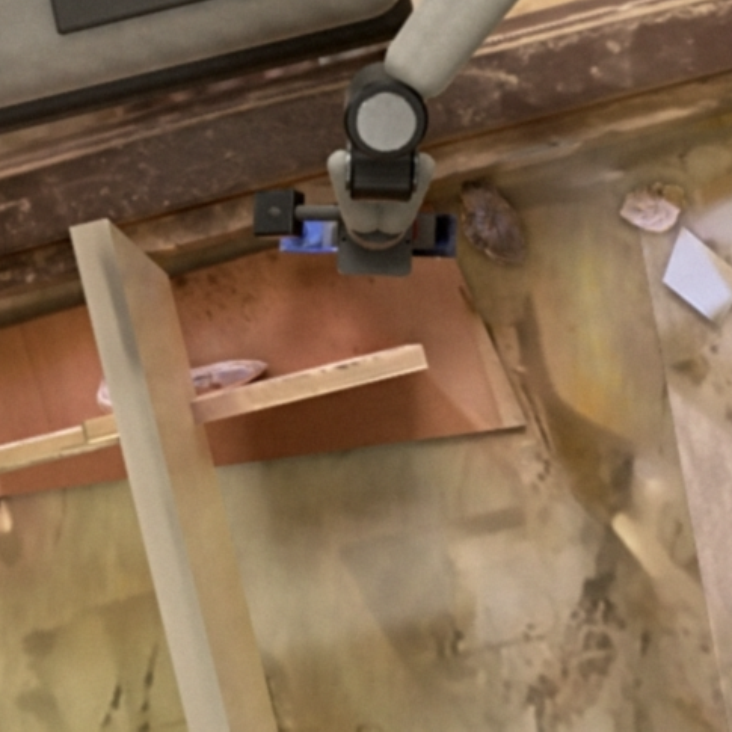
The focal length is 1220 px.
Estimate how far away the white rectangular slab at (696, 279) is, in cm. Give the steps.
Physical span ≈ 5.8 cm
Opposite edges: (682, 297), (716, 255)
Apparent span = sqrt((716 - 682)^2 + (297 - 255)^2) = 54 px
Distance from the camera = focal length * physical span / apparent span = 1220 * 5.8 / 54 = 131.0 cm
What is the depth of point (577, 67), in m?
1.239
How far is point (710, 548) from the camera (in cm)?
126.6
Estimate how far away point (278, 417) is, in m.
1.281
